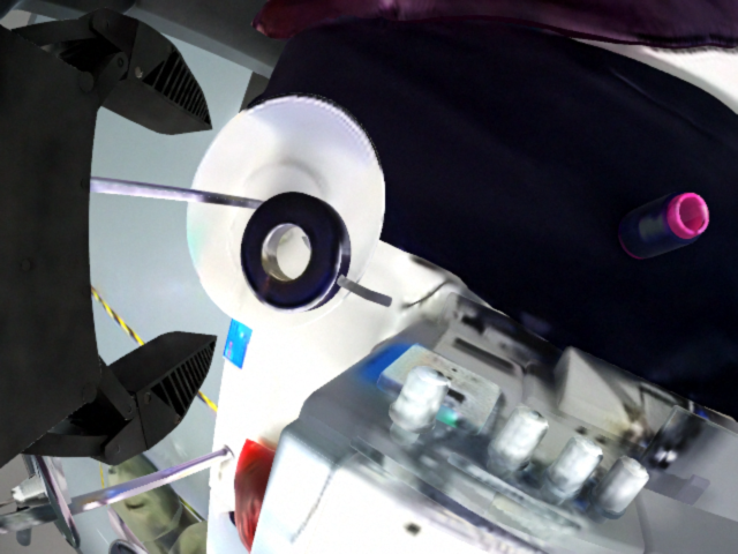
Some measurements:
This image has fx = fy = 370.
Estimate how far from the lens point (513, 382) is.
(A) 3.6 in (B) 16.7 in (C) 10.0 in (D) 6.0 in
(C) 10.0 in
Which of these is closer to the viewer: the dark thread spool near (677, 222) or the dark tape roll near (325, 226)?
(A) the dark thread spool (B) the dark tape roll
(A) the dark thread spool
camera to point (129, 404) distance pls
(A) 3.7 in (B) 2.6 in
(A) 3.7 in
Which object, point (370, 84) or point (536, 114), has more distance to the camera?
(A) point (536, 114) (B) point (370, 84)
(B) point (370, 84)
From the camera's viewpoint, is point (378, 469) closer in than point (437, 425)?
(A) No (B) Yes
(B) Yes
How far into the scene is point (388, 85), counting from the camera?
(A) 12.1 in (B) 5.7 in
(A) 12.1 in
